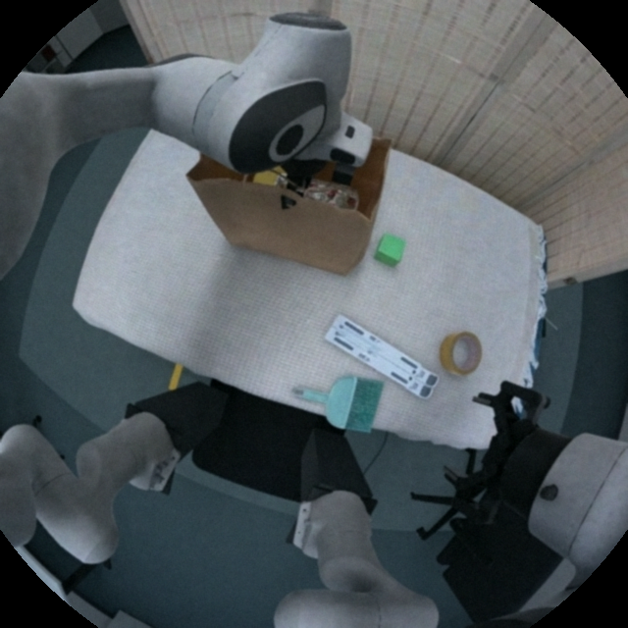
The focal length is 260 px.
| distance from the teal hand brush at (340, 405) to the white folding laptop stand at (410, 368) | 177 mm |
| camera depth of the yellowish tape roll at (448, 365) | 534 mm |
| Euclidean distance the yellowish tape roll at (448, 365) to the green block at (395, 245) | 295 mm |
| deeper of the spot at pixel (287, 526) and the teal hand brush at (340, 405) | The spot at pixel (287, 526) |
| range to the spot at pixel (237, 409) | 1087 mm |
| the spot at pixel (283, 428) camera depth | 1085 mm |
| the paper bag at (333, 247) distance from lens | 445 mm |
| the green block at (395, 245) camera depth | 543 mm |
